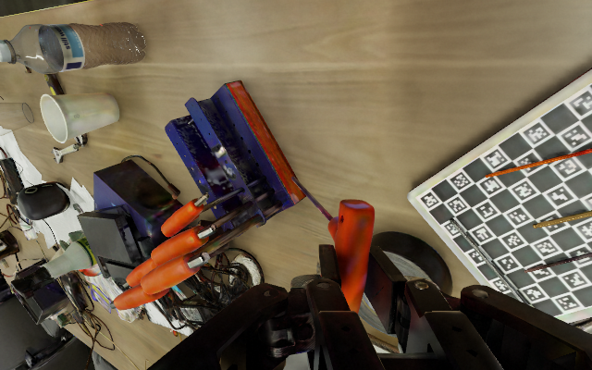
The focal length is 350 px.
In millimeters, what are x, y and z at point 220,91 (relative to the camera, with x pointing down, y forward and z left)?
(-129, 487, 104)

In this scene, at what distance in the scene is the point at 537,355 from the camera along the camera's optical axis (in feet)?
0.334

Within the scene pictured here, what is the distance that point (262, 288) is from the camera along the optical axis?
0.120 meters

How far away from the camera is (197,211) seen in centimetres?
35.3

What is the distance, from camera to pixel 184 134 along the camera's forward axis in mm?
505

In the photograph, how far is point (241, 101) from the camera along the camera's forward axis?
1.607ft

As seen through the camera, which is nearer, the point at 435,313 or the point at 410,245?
the point at 435,313

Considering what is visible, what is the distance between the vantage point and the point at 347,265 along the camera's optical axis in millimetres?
151

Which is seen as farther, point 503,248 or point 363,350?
point 503,248

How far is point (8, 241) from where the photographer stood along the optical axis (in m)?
1.462

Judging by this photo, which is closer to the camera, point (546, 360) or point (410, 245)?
point (546, 360)

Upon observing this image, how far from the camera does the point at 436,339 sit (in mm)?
92

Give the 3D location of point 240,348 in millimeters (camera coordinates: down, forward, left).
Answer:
(45, 97, 15)

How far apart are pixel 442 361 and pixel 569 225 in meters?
0.327

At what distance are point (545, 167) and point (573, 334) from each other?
277 mm

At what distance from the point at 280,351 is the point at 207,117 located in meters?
0.418

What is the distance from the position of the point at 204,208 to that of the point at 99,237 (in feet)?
1.304
